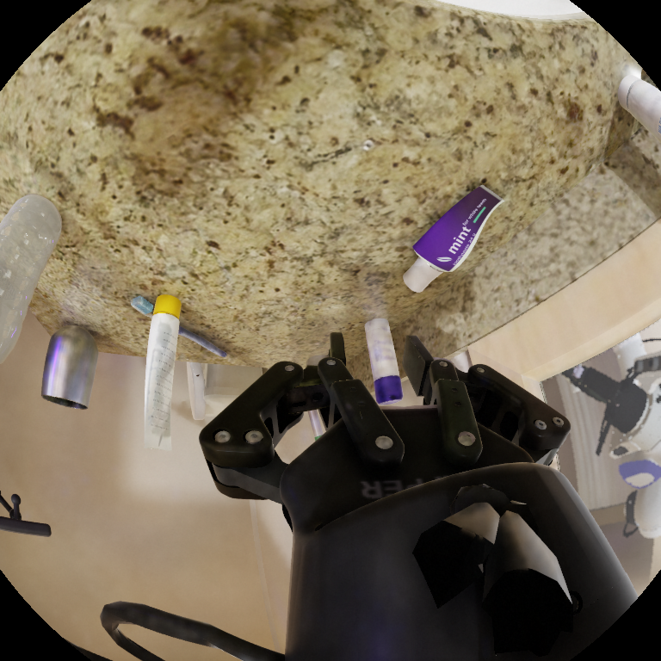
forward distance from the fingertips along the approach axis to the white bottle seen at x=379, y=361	15.9 centimetres
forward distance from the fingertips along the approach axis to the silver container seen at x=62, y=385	4.4 centimetres
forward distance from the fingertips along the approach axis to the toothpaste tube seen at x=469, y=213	7.0 centimetres
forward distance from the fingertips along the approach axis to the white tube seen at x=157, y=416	2.1 centimetres
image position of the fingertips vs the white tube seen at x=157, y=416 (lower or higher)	higher
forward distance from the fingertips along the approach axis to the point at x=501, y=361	6.4 centimetres
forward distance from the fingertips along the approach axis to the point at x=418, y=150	3.8 centimetres
